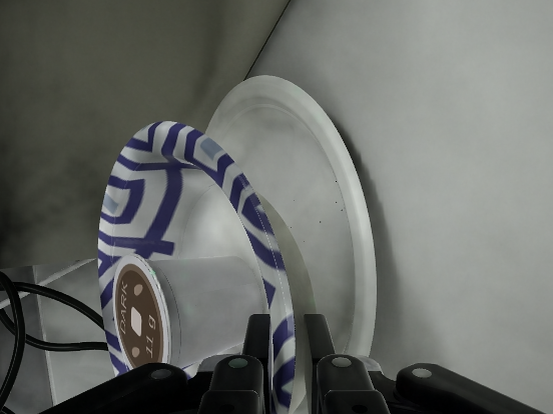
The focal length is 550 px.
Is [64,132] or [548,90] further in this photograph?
[64,132]

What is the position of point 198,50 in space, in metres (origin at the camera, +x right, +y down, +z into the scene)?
(-0.051, -0.103, 0.362)

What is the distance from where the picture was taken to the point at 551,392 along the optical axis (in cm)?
21.9

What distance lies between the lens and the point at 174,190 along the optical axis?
24.4 centimetres

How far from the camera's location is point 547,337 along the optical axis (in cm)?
21.8

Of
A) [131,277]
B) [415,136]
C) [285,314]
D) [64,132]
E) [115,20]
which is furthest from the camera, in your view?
[64,132]

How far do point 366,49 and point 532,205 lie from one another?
124 mm

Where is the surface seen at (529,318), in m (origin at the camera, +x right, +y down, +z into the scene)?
(0.102, 0.045, 0.224)

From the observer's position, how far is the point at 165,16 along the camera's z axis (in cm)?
32.7

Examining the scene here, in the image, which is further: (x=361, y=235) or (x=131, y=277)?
(x=361, y=235)

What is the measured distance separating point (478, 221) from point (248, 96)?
0.175 metres

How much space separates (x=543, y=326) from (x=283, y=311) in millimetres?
123

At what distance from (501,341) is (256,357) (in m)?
0.136

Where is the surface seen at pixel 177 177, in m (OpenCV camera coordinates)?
(-0.042, -0.013, 0.234)

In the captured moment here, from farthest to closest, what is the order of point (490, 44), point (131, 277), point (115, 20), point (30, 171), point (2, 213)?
1. point (2, 213)
2. point (30, 171)
3. point (115, 20)
4. point (490, 44)
5. point (131, 277)

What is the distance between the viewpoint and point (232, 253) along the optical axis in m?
0.233

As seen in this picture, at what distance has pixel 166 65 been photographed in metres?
0.365

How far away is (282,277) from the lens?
6.18 inches

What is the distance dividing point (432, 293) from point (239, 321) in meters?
0.105

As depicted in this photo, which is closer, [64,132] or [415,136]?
[415,136]

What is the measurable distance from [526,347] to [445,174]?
81 millimetres

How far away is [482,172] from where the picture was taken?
238 mm

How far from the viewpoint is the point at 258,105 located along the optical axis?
0.358 m
